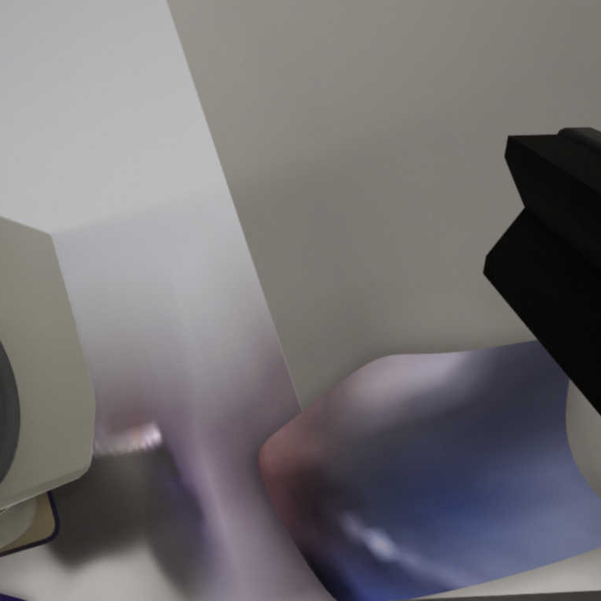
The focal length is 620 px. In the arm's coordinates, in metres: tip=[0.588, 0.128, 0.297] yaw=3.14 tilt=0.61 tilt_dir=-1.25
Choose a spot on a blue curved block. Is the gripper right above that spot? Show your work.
Blue curved block: at (463, 477)
Spot straight below the gripper: (332, 293)
Offset right in the image ≈ 0.062 m
Offset up in the image ≈ -0.097 m
Image right, in the arm's axes = (cos(yaw), sin(yaw)) = (cos(3.14), sin(3.14)) = (-1.000, 0.002)
Image up, in the arm's axes = (-sin(yaw), cos(yaw)) = (-0.002, -1.000)
Move = offset right × image right + offset up × image up = 0.062 × (-1.000, 0.002) + (-0.097) × (-0.002, -1.000) = (-0.062, 0.097) m
Goal = tip + move = (0.588, 0.128) + (-0.062, 0.097) = (0.526, 0.225) m
Distance to move = √((-0.062)² + 0.097²) = 0.115 m
Lined up (within 0.02 m)? 0.115 ≥ 0.02, so no
